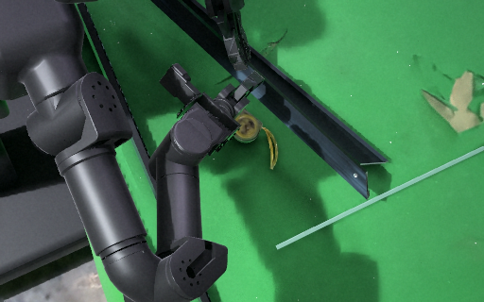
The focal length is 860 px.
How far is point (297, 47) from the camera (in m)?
1.912
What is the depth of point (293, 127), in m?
1.793
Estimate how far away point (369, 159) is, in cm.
186.7
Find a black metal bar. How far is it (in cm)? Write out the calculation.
Position in the image: (204, 41)
Endpoints: (259, 99), (273, 84)
Size in the image = sqrt((273 - 259)**2 + (99 - 84)**2) = 21 px
Actual size ~ 4.5 cm
Distance = focal length * actual size / size in the image = 860 * 4.5 / 21 = 184.3 cm
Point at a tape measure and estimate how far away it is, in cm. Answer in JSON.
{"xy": [244, 119], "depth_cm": 182.7}
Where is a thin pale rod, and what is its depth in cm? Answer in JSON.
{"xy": [313, 230], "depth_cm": 181.6}
